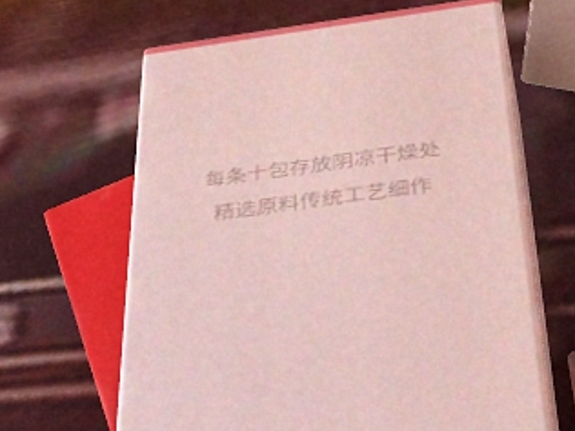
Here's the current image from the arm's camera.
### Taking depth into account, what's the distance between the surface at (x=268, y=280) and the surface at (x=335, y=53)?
66 mm or so.

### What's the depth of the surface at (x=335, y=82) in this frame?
Around 382 mm.

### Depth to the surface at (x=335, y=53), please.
Somewhere near 387 mm.

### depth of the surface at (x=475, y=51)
Maybe 378 mm.

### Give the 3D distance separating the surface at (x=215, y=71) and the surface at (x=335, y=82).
Looks like 31 mm.

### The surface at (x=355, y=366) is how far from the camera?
It's about 335 mm away.

